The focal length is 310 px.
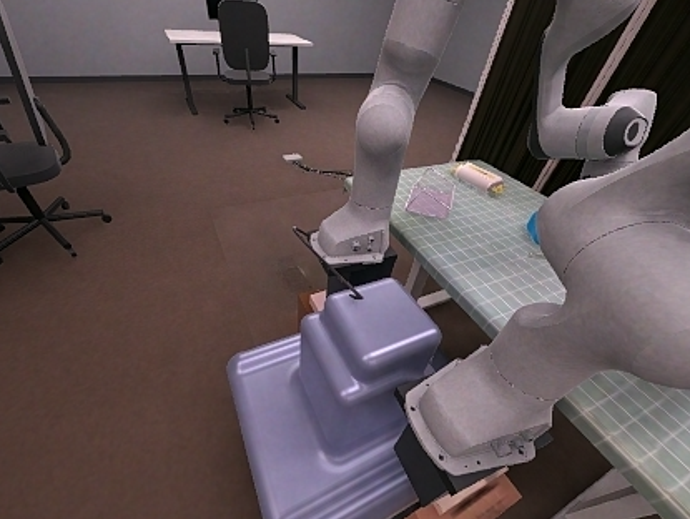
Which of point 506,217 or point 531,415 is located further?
point 506,217

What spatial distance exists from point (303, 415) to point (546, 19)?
160.3 centimetres

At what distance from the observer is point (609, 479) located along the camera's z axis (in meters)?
1.14

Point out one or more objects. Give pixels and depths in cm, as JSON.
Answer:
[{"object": "transparent pink container", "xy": [441, 197], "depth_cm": 117.3}]

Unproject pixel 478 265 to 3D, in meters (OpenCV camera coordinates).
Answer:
(0.371, 0.019, 0.886)

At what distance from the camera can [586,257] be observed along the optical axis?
0.32 meters

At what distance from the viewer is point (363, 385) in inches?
24.17

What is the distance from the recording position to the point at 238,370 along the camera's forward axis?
3.031ft

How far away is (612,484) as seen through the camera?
1.12 m

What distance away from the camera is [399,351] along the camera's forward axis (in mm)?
610

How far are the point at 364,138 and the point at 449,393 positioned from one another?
464mm

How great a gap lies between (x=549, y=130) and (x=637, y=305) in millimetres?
548

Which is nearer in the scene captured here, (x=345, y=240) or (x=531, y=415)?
(x=531, y=415)

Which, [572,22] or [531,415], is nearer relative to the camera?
[531,415]

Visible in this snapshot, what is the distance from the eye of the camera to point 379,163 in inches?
25.70

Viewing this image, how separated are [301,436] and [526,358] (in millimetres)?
645

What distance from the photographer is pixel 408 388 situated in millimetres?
548

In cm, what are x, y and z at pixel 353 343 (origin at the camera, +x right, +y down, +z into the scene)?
(1.4, 17.1, 61.3)
